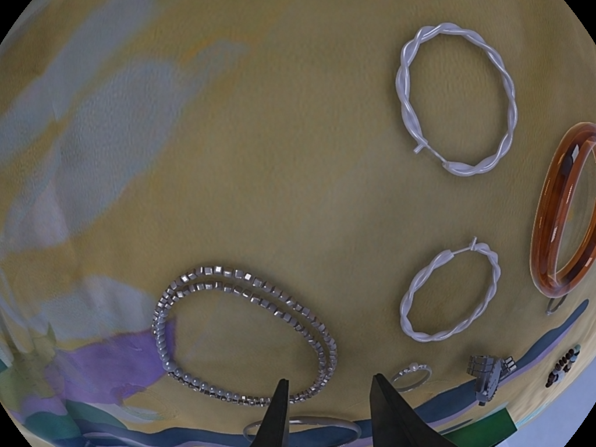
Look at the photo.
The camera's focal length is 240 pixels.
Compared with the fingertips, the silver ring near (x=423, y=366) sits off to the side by 3.9 cm right.
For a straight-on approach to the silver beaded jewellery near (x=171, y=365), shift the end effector 6.1 cm left and 0.0 cm up.
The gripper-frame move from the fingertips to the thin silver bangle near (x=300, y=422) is 1.0 cm left, 4.0 cm down and 1.9 cm forward.
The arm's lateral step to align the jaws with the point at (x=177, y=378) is 6.2 cm left.
